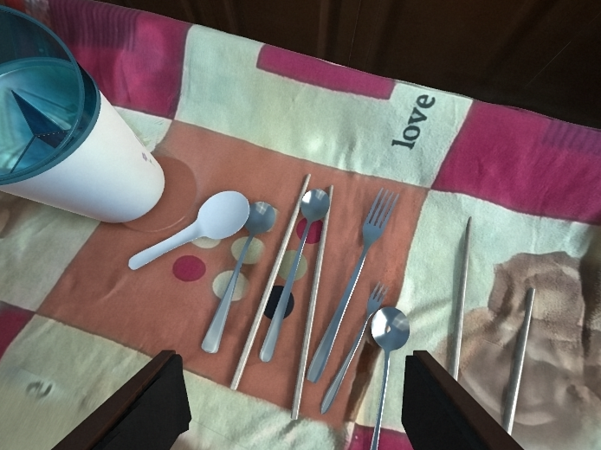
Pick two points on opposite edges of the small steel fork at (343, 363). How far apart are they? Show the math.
Real size ≈ 14.0 cm
Endpoints: (320, 412), (383, 283)
Apparent size = √((383 - 320)² + (412 - 283)²) = 144 px
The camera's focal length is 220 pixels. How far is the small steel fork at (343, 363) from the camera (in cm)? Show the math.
Distance = focal length × real size / apparent size = 220 × 14.0 / 144 = 21.4 cm
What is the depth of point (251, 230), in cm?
25.7
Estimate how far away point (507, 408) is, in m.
0.208
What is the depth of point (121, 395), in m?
0.054
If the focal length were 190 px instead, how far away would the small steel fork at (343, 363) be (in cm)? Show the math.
Distance = focal length × real size / apparent size = 190 × 14.0 / 144 = 18.5 cm
